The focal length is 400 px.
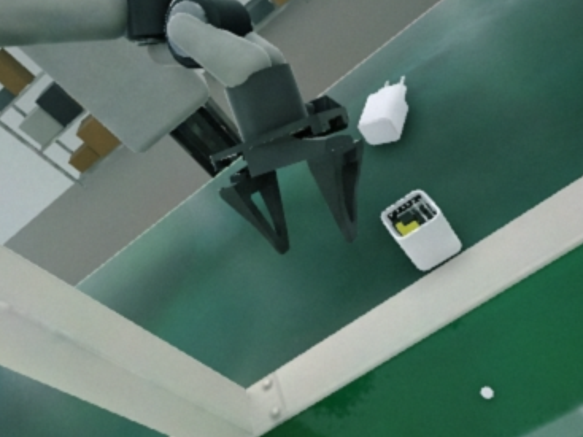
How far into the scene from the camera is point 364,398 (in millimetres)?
307

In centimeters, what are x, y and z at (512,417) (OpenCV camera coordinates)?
(12.5, 11.4, 25.7)

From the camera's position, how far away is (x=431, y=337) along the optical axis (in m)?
0.308

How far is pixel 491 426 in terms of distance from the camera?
259mm

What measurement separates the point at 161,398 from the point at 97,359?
5.9 centimetres

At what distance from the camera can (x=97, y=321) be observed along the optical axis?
24.3cm

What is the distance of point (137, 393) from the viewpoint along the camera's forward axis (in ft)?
0.847

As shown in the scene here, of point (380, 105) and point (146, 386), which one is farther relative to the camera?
point (380, 105)

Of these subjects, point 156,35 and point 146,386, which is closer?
point 146,386

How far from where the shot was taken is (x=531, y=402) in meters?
0.256

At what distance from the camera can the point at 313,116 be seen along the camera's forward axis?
10.77 inches

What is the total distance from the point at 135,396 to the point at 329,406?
14.3 centimetres

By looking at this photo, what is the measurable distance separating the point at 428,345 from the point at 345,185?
131 mm

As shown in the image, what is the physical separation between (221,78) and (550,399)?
29.2 centimetres

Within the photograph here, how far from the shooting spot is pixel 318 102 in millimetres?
375

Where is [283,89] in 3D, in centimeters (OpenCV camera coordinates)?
(-0.8, -9.7, 29.6)
